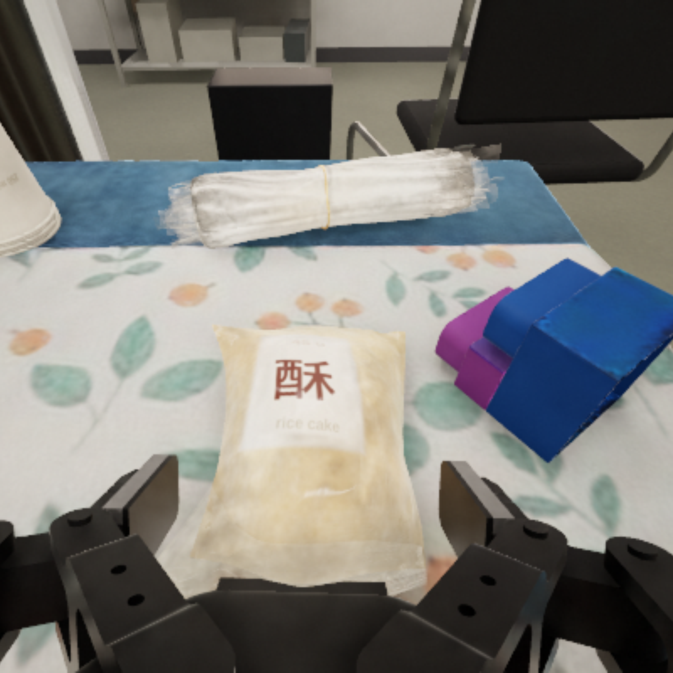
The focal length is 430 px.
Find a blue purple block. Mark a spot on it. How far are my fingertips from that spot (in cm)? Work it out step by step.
Where the fingertips would meet: pixel (308, 478), depth ≈ 14.7 cm
Blue purple block: pixel (603, 333), depth ≈ 16.8 cm
Forward = object depth − fingertip depth = 16.8 − 14.7 = 2.1 cm
Right of the fingertips ≈ 11.5 cm
Down from the fingertips ≈ -4.9 cm
Distance = √(forward² + right² + down²) = √(2.1² + 11.5² + (-4.9)²) = 12.7 cm
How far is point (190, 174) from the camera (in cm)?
40.1
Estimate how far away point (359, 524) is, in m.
0.143
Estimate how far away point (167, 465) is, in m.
0.131
